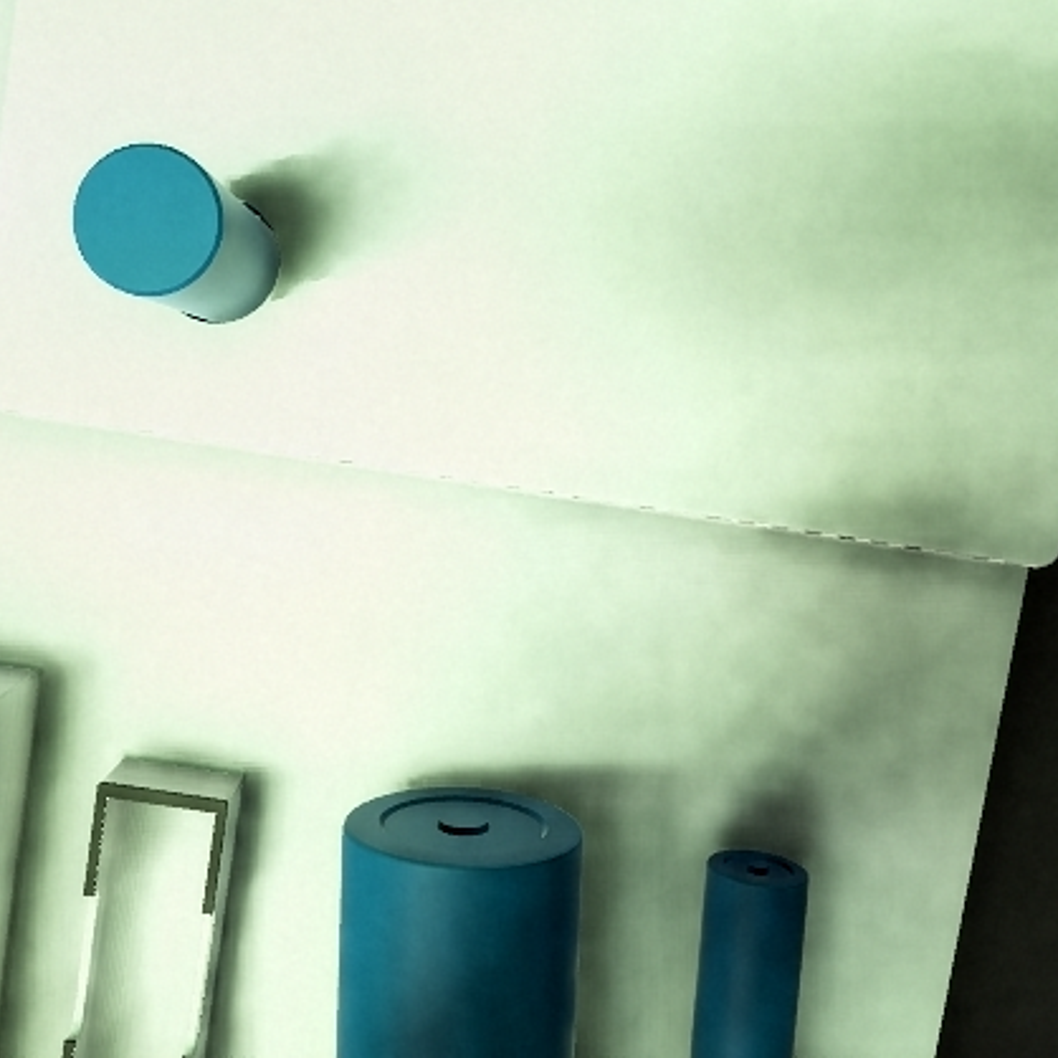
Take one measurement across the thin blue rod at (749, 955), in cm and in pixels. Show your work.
Physical span ~ 1.4 cm
Endpoints: (698, 951), (802, 960)
Apparent span = sqrt((802 - 698)**2 + (960 - 951)**2) = 104 px
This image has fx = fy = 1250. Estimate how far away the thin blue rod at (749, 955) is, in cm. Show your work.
Distance = focal length * physical span / apparent span = 1250 * 1.4 / 104 = 16.8 cm
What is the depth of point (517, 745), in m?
0.186
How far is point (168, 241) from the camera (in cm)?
13.2
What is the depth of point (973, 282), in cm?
16.6
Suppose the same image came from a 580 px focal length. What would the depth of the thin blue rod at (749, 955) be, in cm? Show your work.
Distance = focal length * physical span / apparent span = 580 * 1.4 / 104 = 7.8 cm
